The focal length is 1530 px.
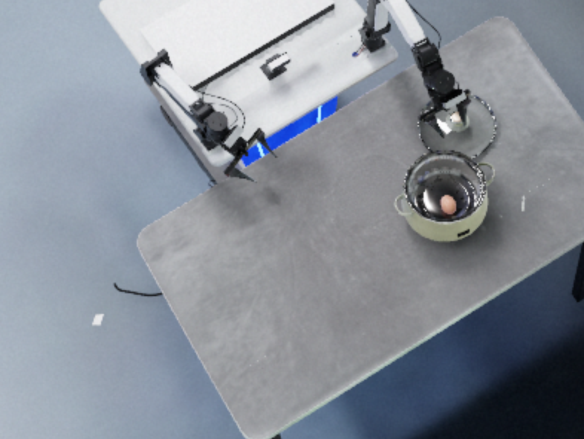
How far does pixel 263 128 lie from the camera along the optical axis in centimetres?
468.4

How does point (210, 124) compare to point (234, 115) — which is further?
point (234, 115)

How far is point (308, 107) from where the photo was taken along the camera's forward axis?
15.437ft

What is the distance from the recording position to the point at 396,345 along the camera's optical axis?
433.8 centimetres

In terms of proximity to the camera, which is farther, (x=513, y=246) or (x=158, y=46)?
(x=158, y=46)

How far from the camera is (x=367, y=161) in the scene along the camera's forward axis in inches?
181.57

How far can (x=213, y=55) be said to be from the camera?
4766 millimetres

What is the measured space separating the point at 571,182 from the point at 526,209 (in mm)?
160

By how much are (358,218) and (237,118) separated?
50.5cm

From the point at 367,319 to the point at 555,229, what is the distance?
61.2 centimetres

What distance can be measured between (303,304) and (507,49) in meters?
1.050

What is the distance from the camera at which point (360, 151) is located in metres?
4.630

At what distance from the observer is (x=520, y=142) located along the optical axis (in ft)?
15.098

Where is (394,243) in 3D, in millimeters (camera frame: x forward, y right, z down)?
(4483, 300, 70)

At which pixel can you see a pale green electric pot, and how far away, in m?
[427,189], 4.498 m

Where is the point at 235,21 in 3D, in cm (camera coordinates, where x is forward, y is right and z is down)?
(481.4, -17.7, -61.8)

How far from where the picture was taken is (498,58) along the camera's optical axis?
15.547 ft
